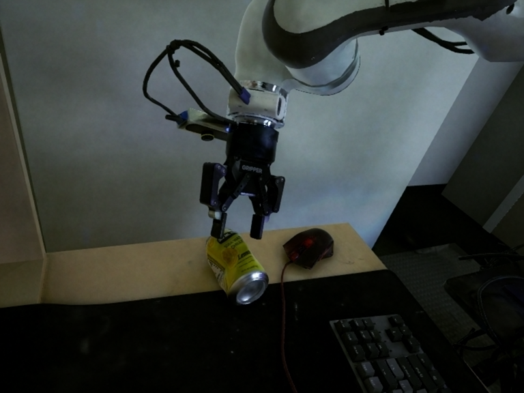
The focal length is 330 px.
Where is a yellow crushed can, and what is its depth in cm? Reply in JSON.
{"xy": [224, 263], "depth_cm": 51.5}
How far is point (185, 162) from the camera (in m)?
0.88
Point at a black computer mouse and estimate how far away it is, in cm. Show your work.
Pixel: (316, 241)
Edges: (298, 233), (316, 262)
Span in the image = sqrt((316 - 298)^2 + (262 - 233)^2) = 34 px
Real span ≈ 6.6 cm
Distance from the camera = focal length * real span / span in the image = 330 * 6.6 / 34 = 64.1 cm
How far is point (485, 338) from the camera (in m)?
1.57
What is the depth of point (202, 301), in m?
0.49
